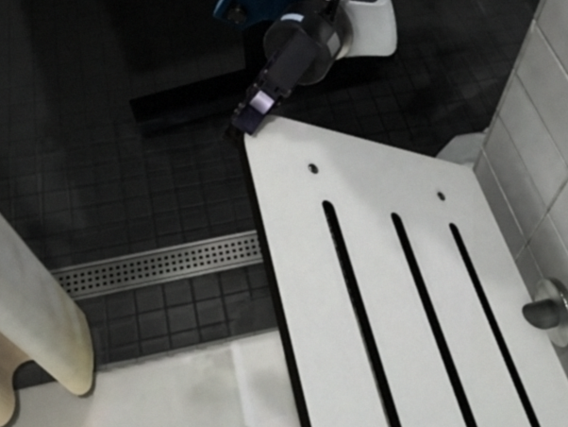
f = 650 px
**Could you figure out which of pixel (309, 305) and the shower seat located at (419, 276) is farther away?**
shower seat located at (419, 276)

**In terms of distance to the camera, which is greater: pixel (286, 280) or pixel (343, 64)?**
pixel (343, 64)

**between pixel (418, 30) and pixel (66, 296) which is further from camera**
pixel (418, 30)

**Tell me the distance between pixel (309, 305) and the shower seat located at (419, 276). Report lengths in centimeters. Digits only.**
15.4

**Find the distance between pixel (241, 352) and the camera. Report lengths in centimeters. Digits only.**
115.9

